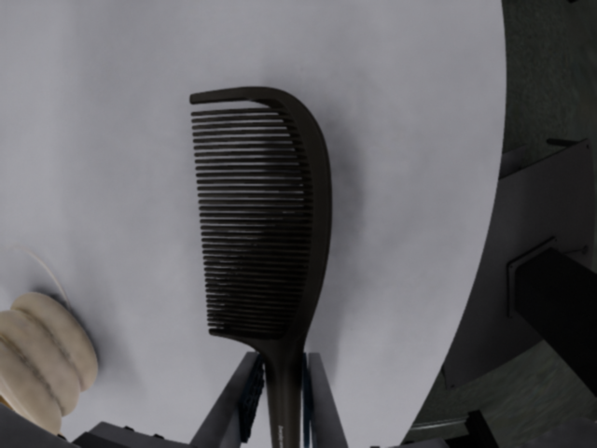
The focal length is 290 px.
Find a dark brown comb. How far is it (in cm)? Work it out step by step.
Position in the image: (254, 315)
Endpoints: (213, 271), (327, 262)
Span in pixels = sqrt((327 - 213)^2 + (271 - 262)^2) = 114 px
Physical span: about 4.6 cm
Depth = focal length * physical span / span in pixels = 290 * 4.6 / 114 = 11.7 cm
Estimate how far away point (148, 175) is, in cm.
14.5
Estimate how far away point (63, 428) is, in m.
0.263
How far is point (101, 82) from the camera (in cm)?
12.8
